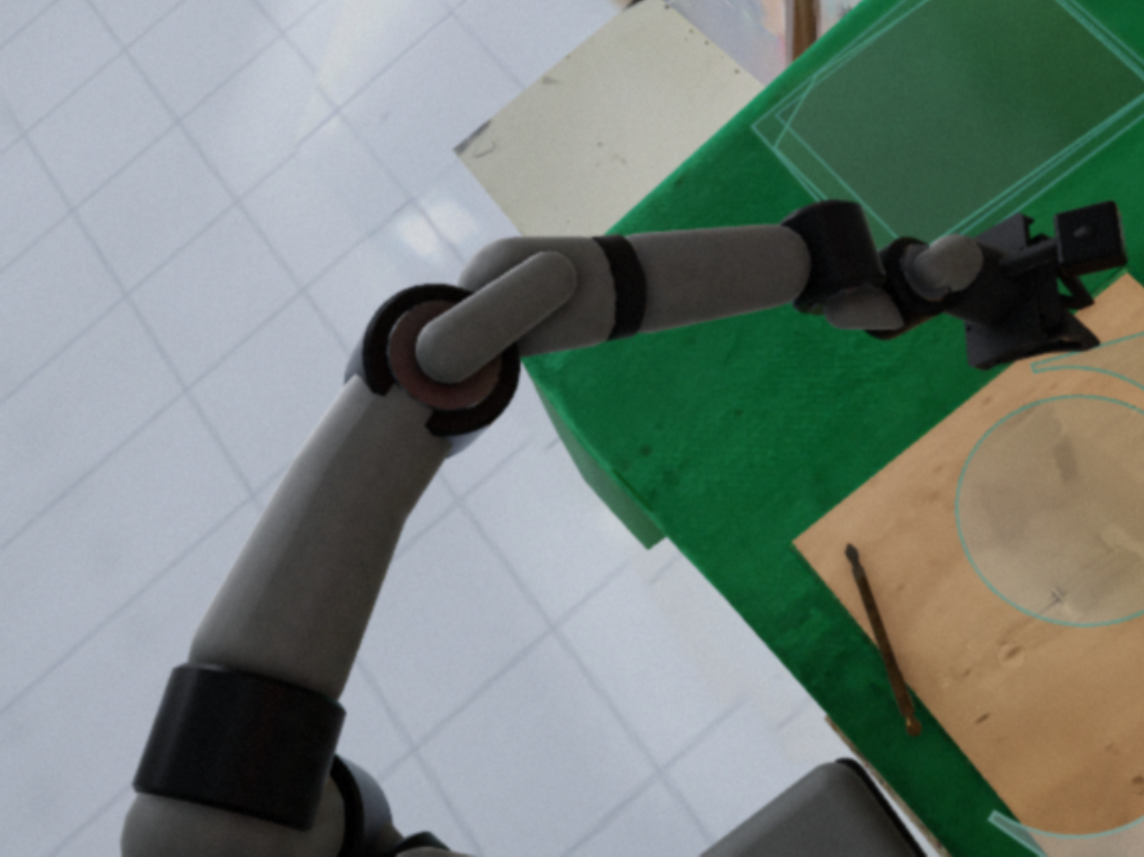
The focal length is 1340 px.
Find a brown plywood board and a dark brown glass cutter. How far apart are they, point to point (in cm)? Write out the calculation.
Brown plywood board: at (1100, 749), depth ≈ 94.3 cm
Dark brown glass cutter: at (915, 729), depth ≈ 97.6 cm
Gap in the image plane ≈ 12.4 cm
Depth gap = 97.6 - 94.3 = 3.3 cm
Straight-line distance = √(gap in the image plane² + depth gap²) = √(12.4² + 3.3²) = 12.8 cm
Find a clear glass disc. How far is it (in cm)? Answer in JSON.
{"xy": [1084, 465], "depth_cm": 102.3}
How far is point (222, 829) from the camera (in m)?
0.609
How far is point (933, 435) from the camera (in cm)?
107.1
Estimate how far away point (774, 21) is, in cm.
204.7
